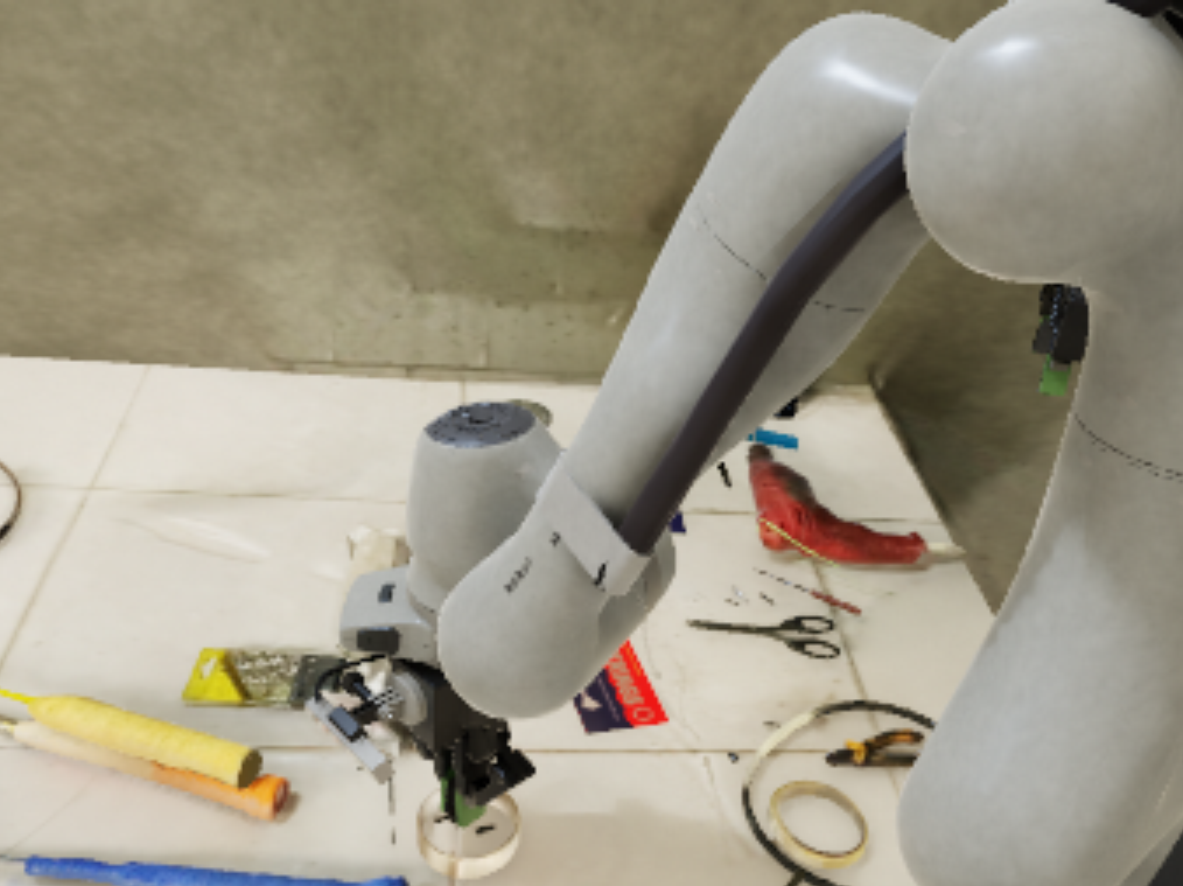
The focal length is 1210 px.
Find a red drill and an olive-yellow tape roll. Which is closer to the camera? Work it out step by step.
Red drill: at (778, 488), depth ≈ 139.0 cm
Olive-yellow tape roll: at (848, 807), depth ≈ 105.5 cm
Depths: 105.5 < 139.0
Closer: olive-yellow tape roll
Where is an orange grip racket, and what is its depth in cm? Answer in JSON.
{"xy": [253, 796], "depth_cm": 96.0}
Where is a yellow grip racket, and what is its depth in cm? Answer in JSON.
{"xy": [218, 754], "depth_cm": 94.2}
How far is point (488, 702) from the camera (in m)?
0.684
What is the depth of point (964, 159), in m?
0.440
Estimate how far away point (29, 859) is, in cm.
88.5
